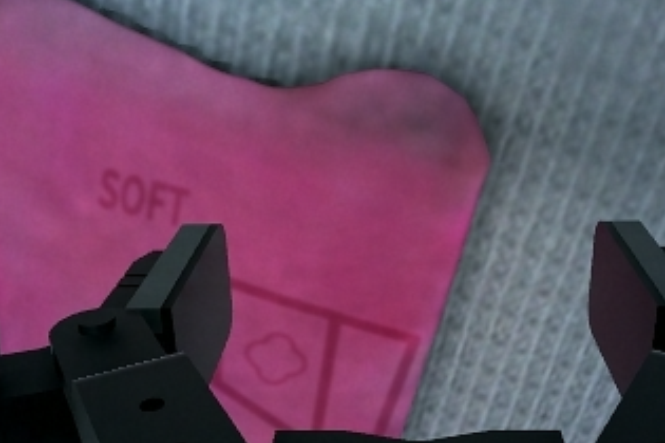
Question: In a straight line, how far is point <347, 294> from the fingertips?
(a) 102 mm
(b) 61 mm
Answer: (a)

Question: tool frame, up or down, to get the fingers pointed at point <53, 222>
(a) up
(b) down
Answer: (b)

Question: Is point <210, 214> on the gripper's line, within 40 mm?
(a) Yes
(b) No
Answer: (b)

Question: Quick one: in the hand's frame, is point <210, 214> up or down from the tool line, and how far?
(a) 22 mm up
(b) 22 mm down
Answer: (b)

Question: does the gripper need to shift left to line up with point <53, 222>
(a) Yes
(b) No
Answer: (a)

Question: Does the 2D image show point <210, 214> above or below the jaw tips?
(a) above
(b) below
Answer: (a)

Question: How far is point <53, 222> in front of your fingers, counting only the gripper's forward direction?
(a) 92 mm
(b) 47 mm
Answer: (a)

